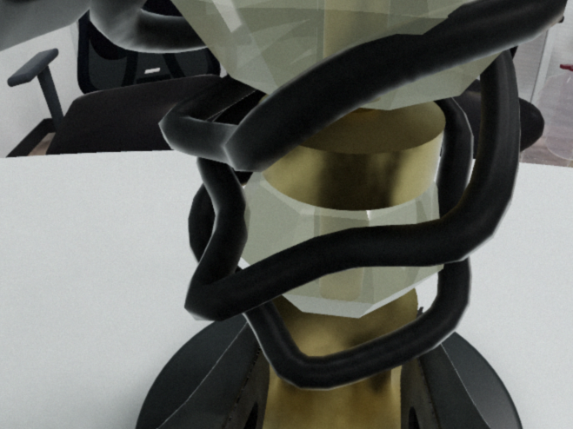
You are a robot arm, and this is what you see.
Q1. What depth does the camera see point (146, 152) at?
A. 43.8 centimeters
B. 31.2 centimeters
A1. B

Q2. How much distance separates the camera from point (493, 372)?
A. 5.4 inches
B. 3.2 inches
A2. A

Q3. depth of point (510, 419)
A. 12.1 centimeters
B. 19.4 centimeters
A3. A

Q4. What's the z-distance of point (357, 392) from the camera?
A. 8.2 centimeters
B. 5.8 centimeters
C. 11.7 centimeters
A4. A

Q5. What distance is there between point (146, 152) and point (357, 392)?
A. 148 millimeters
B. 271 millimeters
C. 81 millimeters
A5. B

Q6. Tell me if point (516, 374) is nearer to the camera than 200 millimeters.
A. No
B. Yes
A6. B

